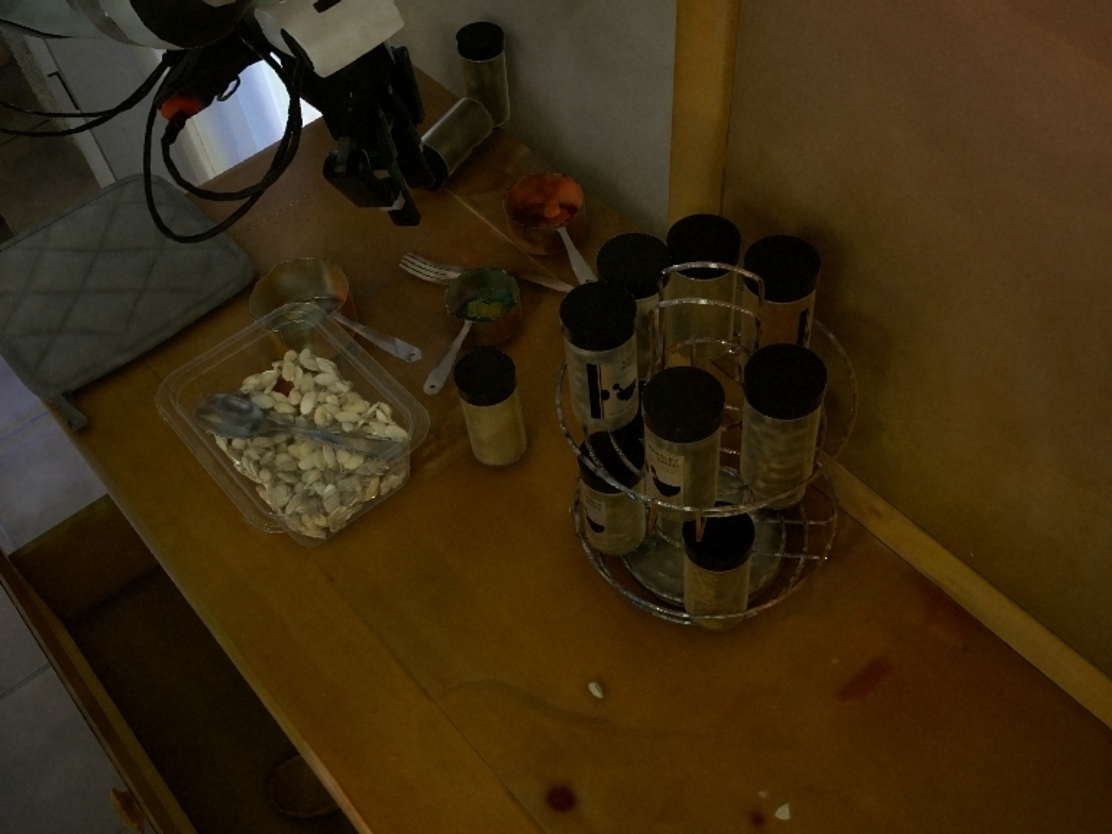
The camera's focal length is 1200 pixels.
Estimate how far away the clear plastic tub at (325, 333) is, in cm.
87.9
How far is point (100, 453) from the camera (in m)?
0.95
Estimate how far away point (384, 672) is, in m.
0.81
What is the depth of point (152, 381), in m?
0.99
